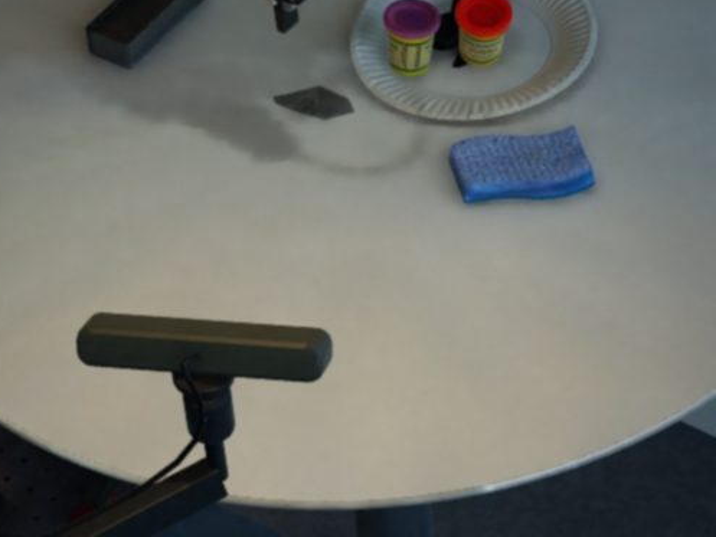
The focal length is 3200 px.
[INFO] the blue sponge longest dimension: 0.1m
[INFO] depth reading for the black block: 3.0m
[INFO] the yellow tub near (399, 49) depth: 2.9m
